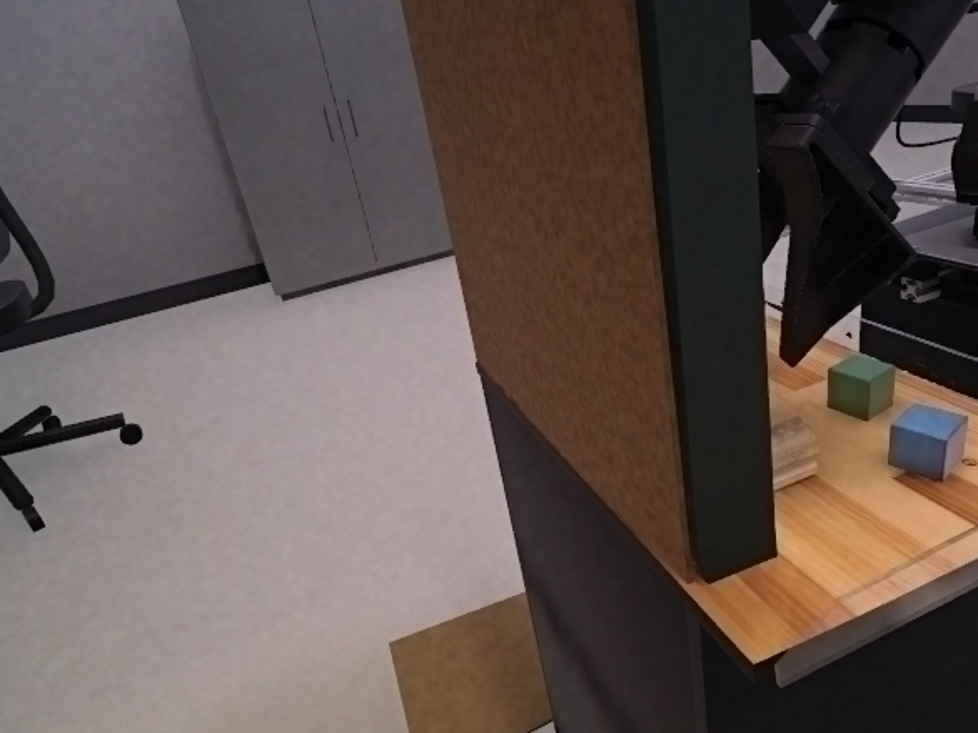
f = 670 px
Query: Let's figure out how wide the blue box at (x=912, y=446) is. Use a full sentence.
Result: The breadth of the blue box at (x=912, y=446) is about 44 mm.
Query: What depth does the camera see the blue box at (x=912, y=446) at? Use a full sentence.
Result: The camera depth at the blue box at (x=912, y=446) is 368 mm.
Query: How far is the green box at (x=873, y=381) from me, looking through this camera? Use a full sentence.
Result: The distance between the lens and the green box at (x=873, y=381) is 418 mm.
